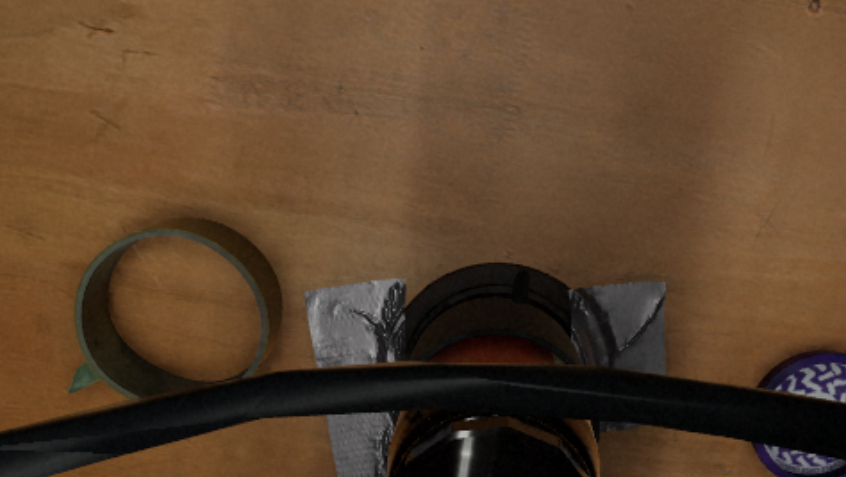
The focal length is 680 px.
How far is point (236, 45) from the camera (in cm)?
29.3
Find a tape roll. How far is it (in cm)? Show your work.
Pixel: (120, 359)
Edges: (75, 303), (281, 316)
Size in the image = sqrt((281 - 75)**2 + (316 - 303)**2) = 206 px
Actual size ~ 8.5 cm
Distance from the camera = focal length * actual size / size in the image = 680 * 8.5 / 206 = 28.1 cm
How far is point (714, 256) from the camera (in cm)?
31.1
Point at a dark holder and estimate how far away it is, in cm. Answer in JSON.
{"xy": [502, 313], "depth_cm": 27.4}
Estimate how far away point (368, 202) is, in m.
0.308
